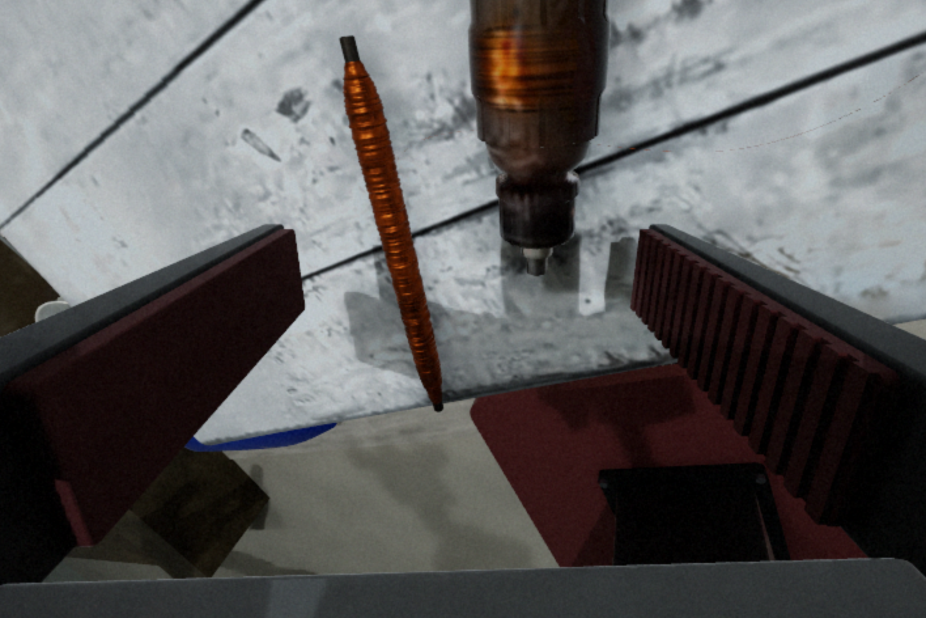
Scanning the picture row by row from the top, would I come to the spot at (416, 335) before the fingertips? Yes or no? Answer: No.
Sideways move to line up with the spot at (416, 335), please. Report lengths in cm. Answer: 2.3 cm to the left.
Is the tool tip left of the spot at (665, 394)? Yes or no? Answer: Yes.
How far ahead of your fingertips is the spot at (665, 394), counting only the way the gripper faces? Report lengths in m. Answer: 0.295 m.
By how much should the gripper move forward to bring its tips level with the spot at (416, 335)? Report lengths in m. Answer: 0.050 m.
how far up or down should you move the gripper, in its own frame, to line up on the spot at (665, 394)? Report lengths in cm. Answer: 24.7 cm down.
